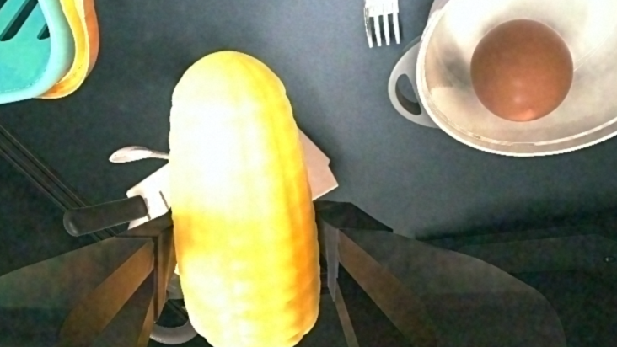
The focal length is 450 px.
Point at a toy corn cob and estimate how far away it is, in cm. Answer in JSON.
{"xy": [229, 258], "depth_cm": 11.1}
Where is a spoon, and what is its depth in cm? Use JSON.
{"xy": [139, 152], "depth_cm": 32.3}
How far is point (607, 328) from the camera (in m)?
0.30
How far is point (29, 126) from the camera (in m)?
0.46
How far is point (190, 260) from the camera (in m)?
0.12
